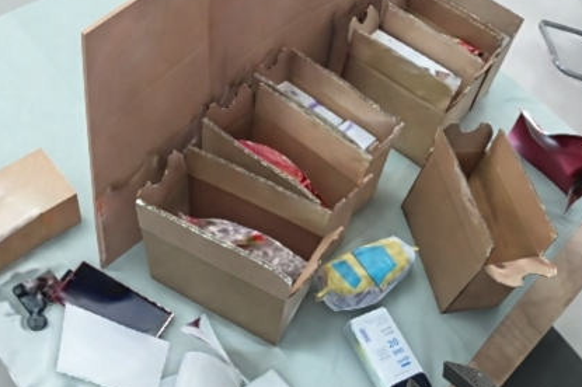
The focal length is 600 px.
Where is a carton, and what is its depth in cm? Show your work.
Pixel: (209, 286)
Opposite edges: (140, 188), (311, 283)
Size in pixels = √((311 - 140)² + (283 - 188)²) = 196 px
True size ≈ 26.3 cm
Depth = focal length × true size / size in pixels = 600 × 26.3 / 196 = 80.5 cm
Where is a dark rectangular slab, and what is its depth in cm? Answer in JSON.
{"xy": [90, 293], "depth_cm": 83.0}
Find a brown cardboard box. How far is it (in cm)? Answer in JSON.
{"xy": [494, 234], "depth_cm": 92.4}
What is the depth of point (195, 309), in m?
0.85
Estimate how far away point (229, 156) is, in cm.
80.4
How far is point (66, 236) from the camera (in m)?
0.88
